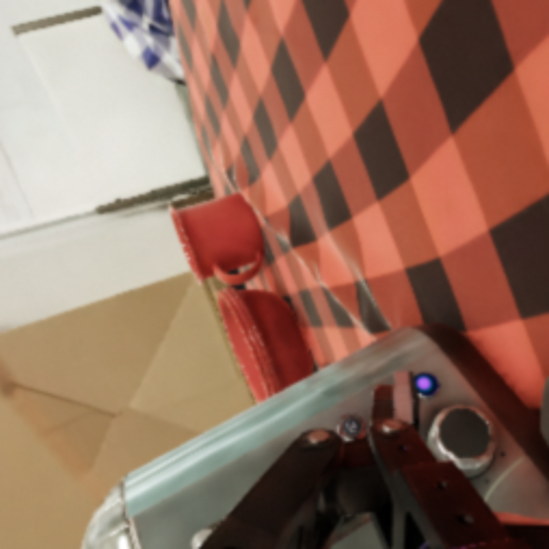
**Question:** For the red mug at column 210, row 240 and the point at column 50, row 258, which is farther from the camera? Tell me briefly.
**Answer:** The more distant is the point at column 50, row 258.

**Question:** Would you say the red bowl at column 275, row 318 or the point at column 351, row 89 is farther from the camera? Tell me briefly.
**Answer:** The red bowl at column 275, row 318, it's more distant.

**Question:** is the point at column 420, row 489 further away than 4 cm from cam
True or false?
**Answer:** True

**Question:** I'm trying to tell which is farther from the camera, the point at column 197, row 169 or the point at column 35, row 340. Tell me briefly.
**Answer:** Farther: the point at column 197, row 169

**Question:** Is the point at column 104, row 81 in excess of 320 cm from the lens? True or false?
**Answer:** False

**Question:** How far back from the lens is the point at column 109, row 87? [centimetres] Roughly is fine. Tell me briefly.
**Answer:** It's roughly 132 cm from the lens.

